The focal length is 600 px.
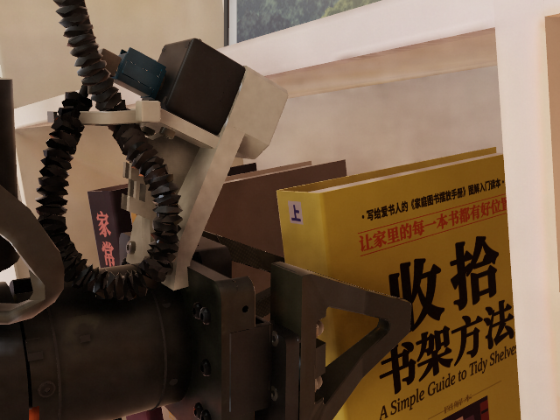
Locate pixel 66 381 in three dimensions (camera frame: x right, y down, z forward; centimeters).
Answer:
(-6.9, 5.6, 19.4)

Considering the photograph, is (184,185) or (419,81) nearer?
(184,185)

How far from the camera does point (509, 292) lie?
1.140 ft

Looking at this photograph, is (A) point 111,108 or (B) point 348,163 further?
(B) point 348,163

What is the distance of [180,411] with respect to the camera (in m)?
0.233

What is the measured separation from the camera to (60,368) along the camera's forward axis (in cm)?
19.3

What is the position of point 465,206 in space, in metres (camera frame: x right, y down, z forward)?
(0.100, -0.002, 0.322)

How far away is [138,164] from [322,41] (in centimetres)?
9.7

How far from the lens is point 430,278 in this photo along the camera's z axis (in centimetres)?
31.1

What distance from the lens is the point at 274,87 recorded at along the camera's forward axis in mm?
234

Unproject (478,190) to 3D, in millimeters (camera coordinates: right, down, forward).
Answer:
(108, -11, 327)

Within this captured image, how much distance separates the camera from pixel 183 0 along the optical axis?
68.8 cm

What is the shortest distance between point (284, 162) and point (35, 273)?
533 millimetres

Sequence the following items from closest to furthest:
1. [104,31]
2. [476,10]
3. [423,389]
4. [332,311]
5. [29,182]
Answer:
[476,10], [332,311], [423,389], [29,182], [104,31]

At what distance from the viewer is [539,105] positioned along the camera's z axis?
184 mm

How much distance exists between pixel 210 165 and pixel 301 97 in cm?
44.5

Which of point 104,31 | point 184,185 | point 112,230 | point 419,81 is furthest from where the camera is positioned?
point 104,31

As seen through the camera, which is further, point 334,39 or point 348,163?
point 348,163

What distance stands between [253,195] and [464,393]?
192 mm

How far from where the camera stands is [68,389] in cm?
19.5

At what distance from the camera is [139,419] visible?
0.527 meters

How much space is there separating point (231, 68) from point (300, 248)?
0.327ft

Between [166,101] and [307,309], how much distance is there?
0.089 meters
